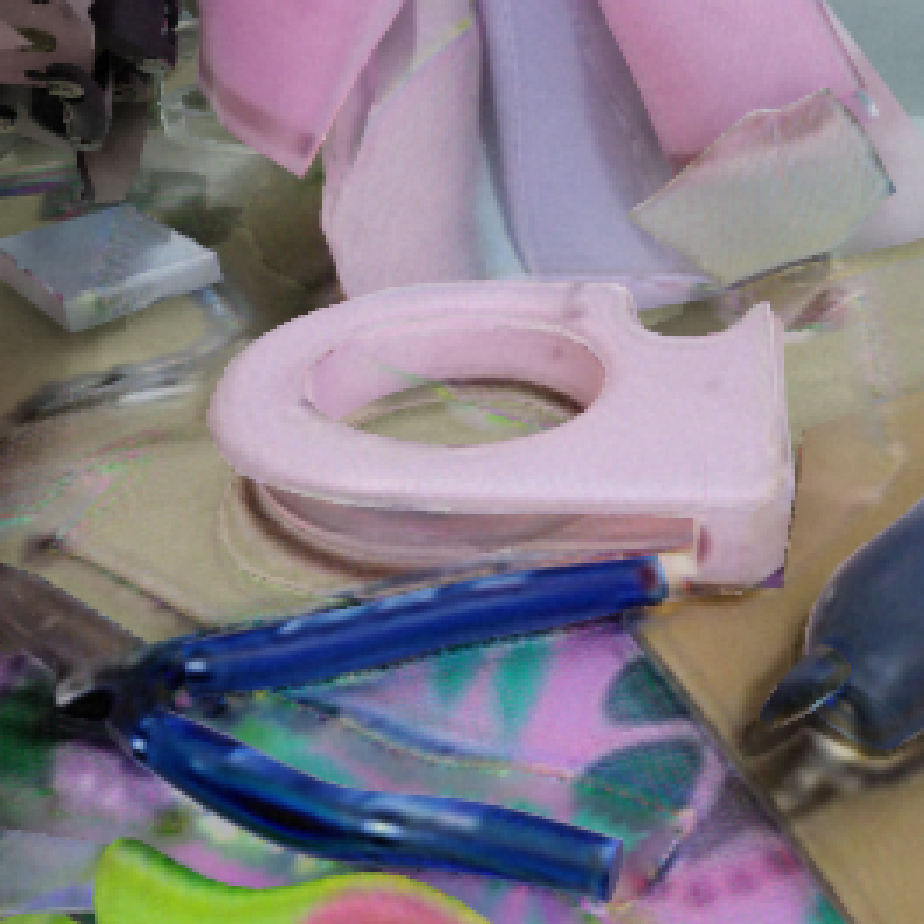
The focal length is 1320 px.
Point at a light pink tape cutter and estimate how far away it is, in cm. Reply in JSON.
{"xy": [673, 463], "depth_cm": 28.5}
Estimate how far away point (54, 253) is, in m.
0.403
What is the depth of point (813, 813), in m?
0.232
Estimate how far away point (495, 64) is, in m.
0.352
